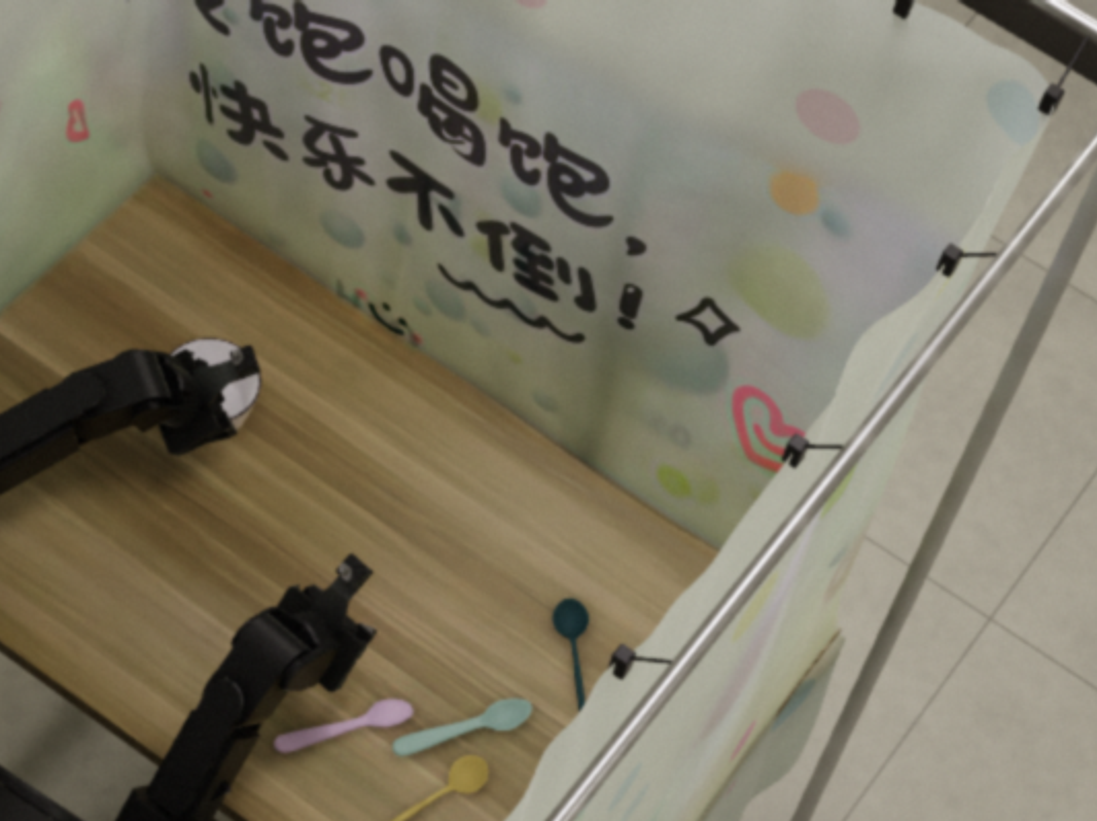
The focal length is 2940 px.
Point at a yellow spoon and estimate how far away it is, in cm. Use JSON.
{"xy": [462, 776], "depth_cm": 315.1}
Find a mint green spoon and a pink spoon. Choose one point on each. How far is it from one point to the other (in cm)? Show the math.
Mint green spoon: at (507, 721), depth ~ 319.4 cm
Pink spoon: at (390, 717), depth ~ 316.8 cm
Offset across the image ~ 12.6 cm
Depth offset = 319.4 - 316.8 = 2.6 cm
Distance = sqrt(offset across the image**2 + depth offset**2) = sqrt(12.6**2 + 2.6**2) = 12.9 cm
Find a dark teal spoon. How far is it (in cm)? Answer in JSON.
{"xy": [564, 612], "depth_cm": 327.1}
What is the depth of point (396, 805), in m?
3.125
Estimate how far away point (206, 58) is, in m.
3.242
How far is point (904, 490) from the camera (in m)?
4.325
